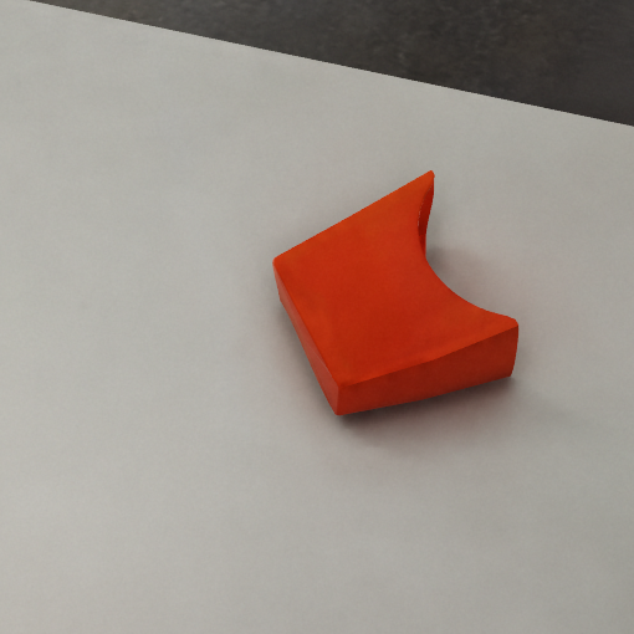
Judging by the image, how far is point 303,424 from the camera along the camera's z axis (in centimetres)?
53.1

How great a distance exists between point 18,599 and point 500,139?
0.876ft

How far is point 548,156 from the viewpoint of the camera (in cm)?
60.1

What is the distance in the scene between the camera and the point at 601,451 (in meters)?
0.52

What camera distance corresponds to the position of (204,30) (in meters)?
1.88

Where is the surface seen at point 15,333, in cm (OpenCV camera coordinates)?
(-11.3, 0.6, 55.6)

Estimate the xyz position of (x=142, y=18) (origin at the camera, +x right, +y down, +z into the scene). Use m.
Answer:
(-0.220, -0.378, 1.890)

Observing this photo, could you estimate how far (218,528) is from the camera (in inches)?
19.98

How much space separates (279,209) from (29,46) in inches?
5.55

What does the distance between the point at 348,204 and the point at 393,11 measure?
4.416 ft

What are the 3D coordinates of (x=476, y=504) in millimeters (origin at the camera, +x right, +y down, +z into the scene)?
(56, 65, 511)

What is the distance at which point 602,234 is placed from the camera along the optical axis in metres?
0.58

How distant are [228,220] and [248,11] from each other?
53.33 inches

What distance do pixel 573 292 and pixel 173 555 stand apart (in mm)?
183

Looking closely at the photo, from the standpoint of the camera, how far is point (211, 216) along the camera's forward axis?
58.6cm

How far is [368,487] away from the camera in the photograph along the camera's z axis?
51.5cm

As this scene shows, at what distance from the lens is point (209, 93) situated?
624mm
